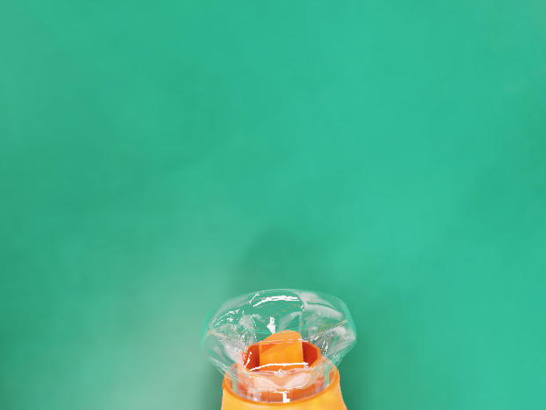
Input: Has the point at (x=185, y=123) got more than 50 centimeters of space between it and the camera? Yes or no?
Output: No
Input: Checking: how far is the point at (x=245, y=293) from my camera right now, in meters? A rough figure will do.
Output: Its depth is about 0.25 meters.
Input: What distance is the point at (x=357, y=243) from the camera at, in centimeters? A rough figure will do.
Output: Around 26 centimeters.
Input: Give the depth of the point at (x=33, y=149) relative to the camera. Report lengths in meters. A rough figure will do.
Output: The depth is 0.22 meters.
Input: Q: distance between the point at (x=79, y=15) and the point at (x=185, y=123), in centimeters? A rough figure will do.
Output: 6 centimeters or so.
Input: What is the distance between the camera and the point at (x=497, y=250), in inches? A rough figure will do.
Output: It's about 11 inches away.
